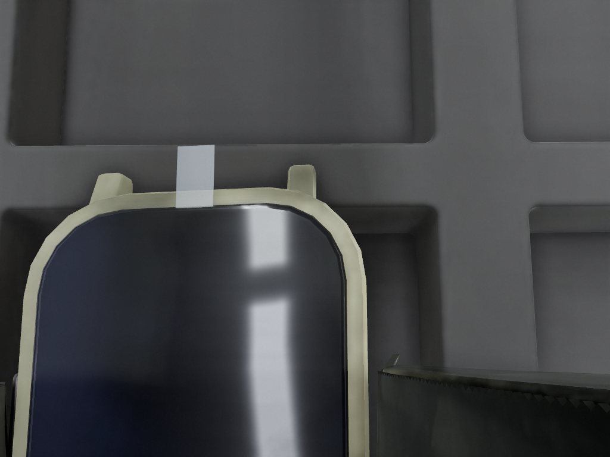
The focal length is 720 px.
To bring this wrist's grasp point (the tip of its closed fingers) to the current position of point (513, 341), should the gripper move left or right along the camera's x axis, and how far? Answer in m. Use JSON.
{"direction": "right", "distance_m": 0.040}

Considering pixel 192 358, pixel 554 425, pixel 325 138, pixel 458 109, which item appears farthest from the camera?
pixel 325 138

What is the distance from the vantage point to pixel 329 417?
80mm

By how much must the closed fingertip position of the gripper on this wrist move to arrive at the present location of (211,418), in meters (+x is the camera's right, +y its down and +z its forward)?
(0.002, -0.002, -0.005)

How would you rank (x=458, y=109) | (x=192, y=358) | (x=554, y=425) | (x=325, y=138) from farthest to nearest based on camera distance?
1. (x=325, y=138)
2. (x=458, y=109)
3. (x=192, y=358)
4. (x=554, y=425)

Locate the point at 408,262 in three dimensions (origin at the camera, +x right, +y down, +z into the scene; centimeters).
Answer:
(1.7, 0.6, 12.0)

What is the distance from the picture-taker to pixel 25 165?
10.1 cm

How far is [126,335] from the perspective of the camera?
0.082 meters

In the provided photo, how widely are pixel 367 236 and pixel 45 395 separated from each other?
0.059m

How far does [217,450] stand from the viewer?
3.13 inches

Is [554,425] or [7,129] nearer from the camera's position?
[554,425]

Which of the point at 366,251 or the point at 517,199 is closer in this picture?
the point at 517,199

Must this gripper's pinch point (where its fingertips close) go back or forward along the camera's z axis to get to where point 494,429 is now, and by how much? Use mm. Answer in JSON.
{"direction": "back", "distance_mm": 47}

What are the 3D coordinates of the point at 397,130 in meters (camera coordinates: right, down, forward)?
(0.016, -0.017, 0.124)

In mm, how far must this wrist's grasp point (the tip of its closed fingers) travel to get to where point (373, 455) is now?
39

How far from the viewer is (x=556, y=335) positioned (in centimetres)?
11.7

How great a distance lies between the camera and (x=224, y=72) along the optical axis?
0.126 m

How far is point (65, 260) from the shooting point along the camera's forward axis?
0.083m

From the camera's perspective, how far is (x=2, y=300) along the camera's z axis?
0.100 meters

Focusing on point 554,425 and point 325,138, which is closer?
point 554,425

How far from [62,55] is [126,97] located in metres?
0.013

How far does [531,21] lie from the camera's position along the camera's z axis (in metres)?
0.128

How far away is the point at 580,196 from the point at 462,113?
2.0cm

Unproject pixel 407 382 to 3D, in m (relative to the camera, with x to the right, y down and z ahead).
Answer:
(0.009, 0.013, 0.061)

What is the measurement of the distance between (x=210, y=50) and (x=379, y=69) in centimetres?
3.0

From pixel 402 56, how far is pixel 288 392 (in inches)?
2.73
